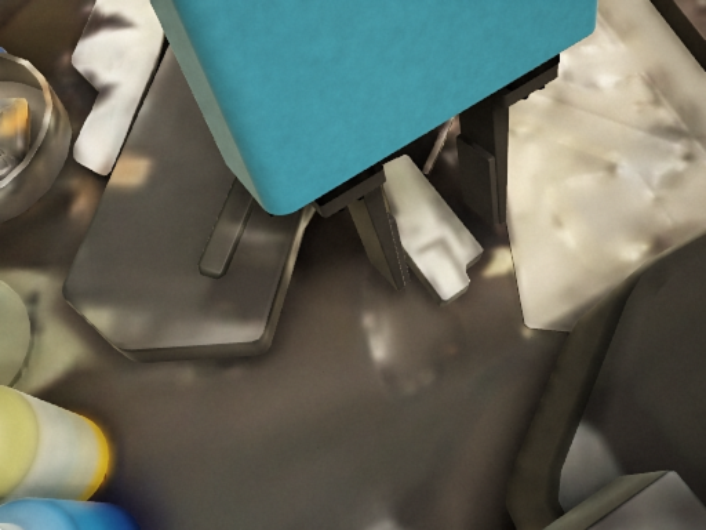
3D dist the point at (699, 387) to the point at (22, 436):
23 cm
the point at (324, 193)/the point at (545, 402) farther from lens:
the point at (545, 402)
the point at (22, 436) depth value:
21 cm
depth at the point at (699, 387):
23 cm
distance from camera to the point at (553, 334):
31 cm
